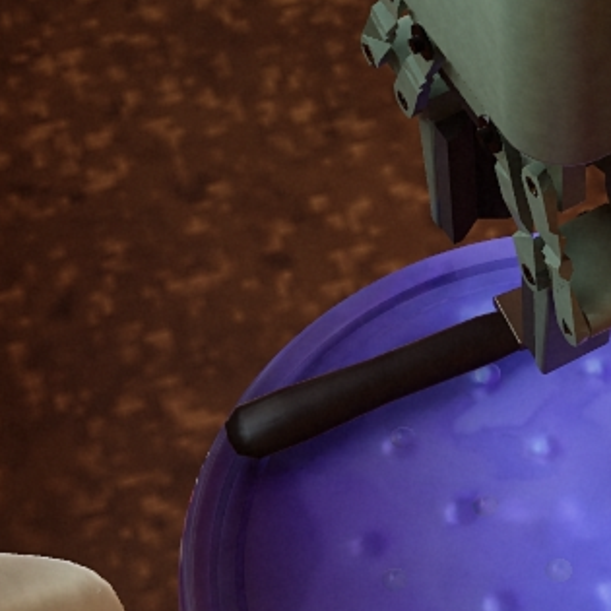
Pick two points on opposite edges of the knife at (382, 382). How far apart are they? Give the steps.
Real size ≈ 1.5 cm
Edges: (372, 359), (391, 403)
Apparent size = √((391 - 372)² + (403 - 359)²) = 48 px
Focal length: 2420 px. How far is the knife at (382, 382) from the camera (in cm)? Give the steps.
Depth = focal length × real size / apparent size = 2420 × 1.5 / 48 = 75.6 cm
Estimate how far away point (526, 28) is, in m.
0.542
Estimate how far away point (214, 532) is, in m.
0.721
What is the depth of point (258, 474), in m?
0.733
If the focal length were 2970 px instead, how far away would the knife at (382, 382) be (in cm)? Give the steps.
Depth = focal length × real size / apparent size = 2970 × 1.5 / 48 = 92.8 cm
